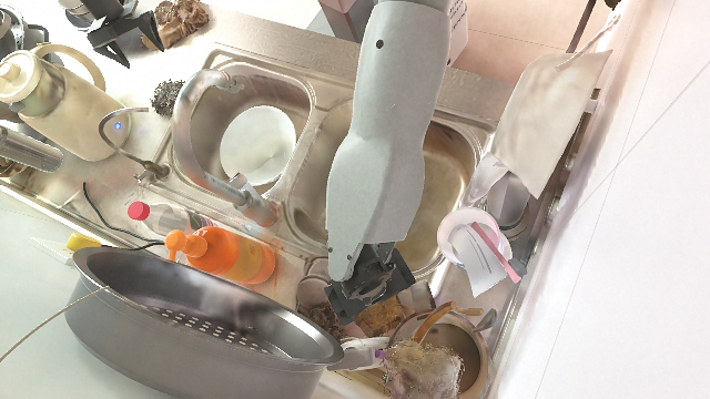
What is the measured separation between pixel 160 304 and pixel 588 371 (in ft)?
1.613

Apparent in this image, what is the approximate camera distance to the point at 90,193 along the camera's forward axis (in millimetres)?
1034

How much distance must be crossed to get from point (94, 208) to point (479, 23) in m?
1.520

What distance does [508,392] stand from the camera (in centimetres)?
45.5

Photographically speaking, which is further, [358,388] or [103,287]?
[358,388]

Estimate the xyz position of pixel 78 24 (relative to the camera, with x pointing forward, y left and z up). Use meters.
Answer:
(1.116, 0.696, 0.439)

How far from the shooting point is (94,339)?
13.59 inches

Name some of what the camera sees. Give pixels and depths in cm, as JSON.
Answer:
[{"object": "cylindrical container", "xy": [9, 143], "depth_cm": 95.7}, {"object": "cream draped cloth", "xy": [520, 133], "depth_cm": 47.6}, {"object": "round container", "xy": [456, 346], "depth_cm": 74.3}, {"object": "cream electric kettle", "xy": [36, 104], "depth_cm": 87.2}]

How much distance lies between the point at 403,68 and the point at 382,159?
4.05 inches

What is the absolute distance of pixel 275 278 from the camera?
862mm

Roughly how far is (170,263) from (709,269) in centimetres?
54.6

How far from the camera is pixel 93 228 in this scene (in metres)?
0.995

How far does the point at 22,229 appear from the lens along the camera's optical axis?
2.403ft

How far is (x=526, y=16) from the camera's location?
1.737 metres

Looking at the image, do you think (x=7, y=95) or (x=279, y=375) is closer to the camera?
(x=279, y=375)

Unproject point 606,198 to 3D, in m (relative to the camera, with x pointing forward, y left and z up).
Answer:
(0.327, -0.185, 0.000)

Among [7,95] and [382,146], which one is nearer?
[382,146]

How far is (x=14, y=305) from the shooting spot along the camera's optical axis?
1.369 feet
